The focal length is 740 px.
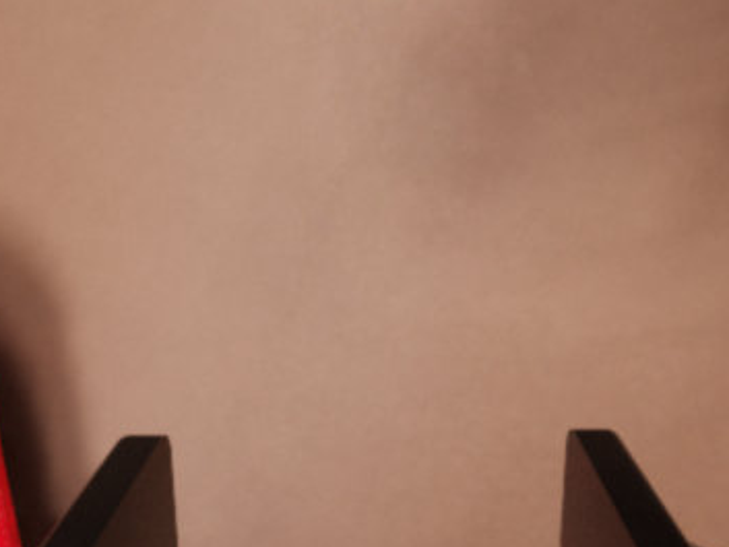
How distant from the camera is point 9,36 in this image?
204mm

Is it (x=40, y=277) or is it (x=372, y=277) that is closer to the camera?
(x=372, y=277)

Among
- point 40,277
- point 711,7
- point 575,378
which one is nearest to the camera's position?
point 711,7

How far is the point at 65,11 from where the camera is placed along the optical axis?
7.83 inches

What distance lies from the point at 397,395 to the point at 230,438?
0.176 ft

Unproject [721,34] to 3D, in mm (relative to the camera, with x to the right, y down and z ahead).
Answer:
(83, -56, 169)

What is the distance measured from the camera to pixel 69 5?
19.8cm

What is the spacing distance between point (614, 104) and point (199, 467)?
158 millimetres

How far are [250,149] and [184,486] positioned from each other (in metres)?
0.107

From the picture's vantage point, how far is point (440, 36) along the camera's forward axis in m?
0.181

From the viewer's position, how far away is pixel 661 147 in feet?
0.586

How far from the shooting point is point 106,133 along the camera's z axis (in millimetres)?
206

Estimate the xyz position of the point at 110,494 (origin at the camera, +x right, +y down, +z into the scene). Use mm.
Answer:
(-29, 25, 86)

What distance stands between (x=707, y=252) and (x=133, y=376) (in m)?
0.165

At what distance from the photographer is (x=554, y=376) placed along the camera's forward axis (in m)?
0.200

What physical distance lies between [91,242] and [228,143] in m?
0.052

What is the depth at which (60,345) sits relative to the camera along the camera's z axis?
22.8 centimetres

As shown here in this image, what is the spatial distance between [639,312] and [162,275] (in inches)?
5.17

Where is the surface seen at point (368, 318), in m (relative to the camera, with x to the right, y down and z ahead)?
(0.001, 0.012, 0.206)

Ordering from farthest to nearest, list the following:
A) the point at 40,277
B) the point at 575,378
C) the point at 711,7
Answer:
the point at 40,277, the point at 575,378, the point at 711,7

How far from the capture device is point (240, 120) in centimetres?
19.8

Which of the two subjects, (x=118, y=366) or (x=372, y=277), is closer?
(x=372, y=277)

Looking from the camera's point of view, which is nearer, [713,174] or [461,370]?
[713,174]
